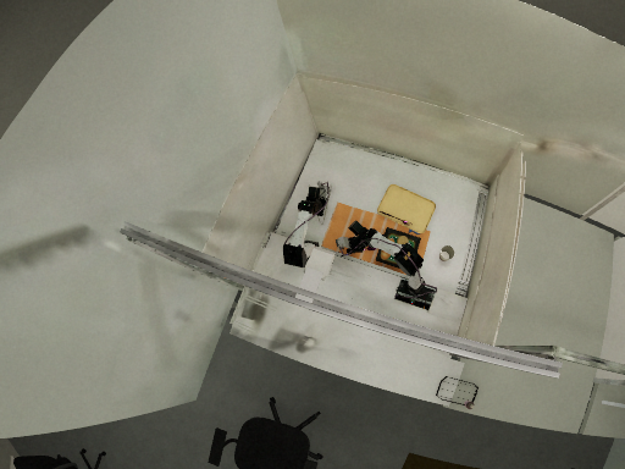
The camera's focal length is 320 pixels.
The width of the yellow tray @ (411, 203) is 31 centimeters.
